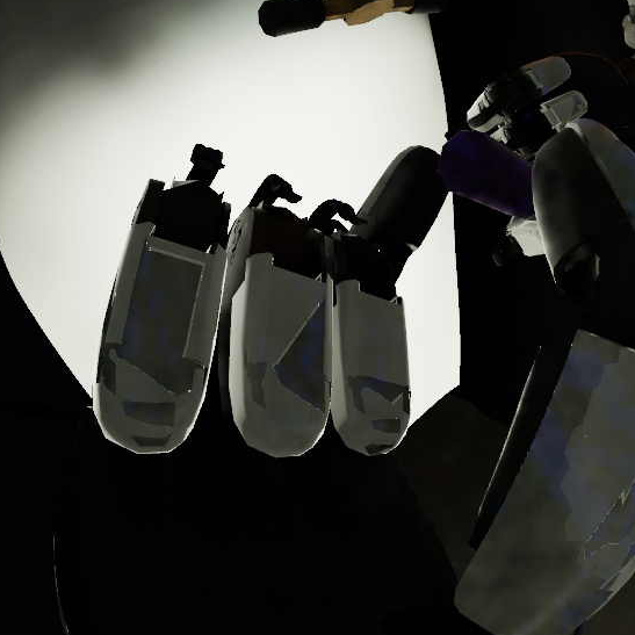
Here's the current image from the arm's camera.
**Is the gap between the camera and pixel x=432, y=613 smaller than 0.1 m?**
yes

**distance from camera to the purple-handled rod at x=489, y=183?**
about 0.10 m

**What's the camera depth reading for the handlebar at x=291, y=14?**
about 0.13 m

